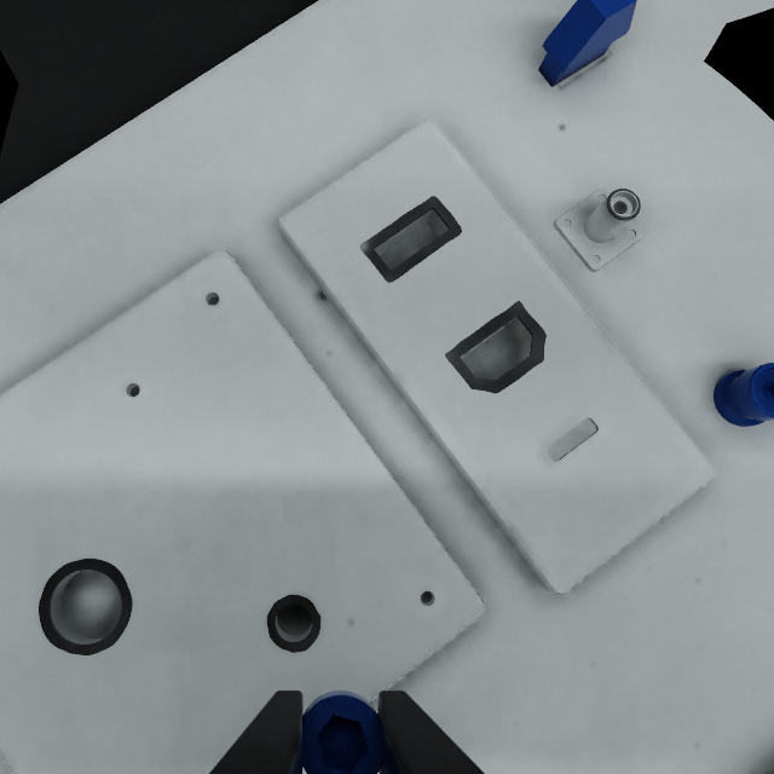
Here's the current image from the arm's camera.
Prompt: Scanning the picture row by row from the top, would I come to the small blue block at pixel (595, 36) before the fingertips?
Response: yes

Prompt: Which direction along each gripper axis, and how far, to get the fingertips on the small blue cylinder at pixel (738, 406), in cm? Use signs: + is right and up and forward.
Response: [10.3, 3.5, 7.3]

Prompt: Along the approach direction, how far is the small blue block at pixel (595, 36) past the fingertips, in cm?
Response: 9.2

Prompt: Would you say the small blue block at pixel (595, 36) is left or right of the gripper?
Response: right

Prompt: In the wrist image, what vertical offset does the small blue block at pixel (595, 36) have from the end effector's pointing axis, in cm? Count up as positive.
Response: 12.7

